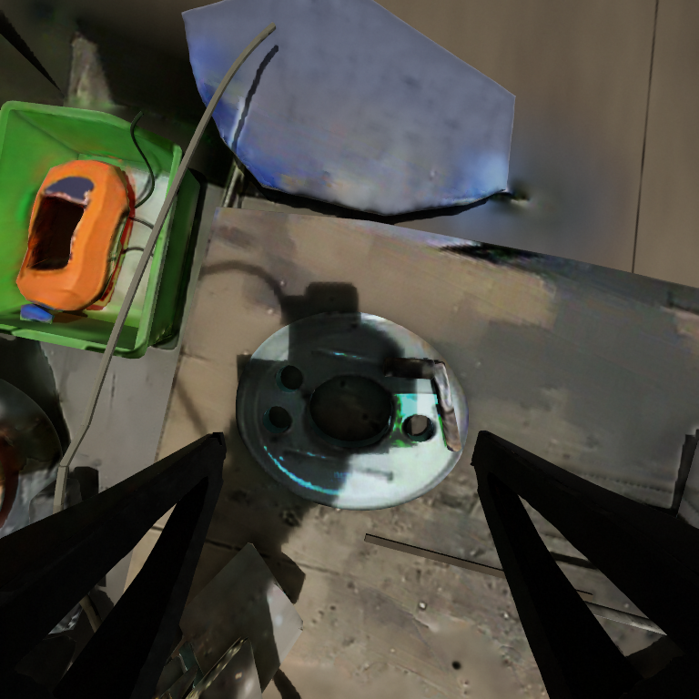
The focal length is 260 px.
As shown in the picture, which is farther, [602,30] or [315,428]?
[602,30]

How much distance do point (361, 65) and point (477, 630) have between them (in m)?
0.681

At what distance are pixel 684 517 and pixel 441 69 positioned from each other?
0.586 metres

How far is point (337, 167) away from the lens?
406 mm

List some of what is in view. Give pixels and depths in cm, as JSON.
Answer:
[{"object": "orange plastic casing", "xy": [98, 206], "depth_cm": 44.0}, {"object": "long thin strip", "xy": [481, 567], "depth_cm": 23.1}, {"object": "round grey metal plate", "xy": [342, 337], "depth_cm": 22.1}, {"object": "cable", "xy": [268, 28], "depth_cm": 33.5}]

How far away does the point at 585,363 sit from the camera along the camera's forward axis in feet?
0.765

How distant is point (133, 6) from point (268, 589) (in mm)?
944

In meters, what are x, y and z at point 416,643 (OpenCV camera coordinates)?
(0.060, 0.262, 0.235)

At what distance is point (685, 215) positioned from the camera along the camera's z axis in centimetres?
49.2

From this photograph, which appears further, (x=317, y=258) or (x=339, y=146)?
(x=339, y=146)

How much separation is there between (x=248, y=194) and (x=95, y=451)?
1.851 ft

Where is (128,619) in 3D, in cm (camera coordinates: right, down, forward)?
(-5.2, 6.4, 6.2)

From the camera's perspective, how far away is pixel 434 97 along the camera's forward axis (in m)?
0.387

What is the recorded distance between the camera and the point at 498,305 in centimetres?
23.5

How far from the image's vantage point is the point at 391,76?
383mm

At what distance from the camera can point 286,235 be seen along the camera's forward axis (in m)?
0.238

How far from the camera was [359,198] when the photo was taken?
16.15 inches

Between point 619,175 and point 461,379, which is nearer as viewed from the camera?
point 461,379
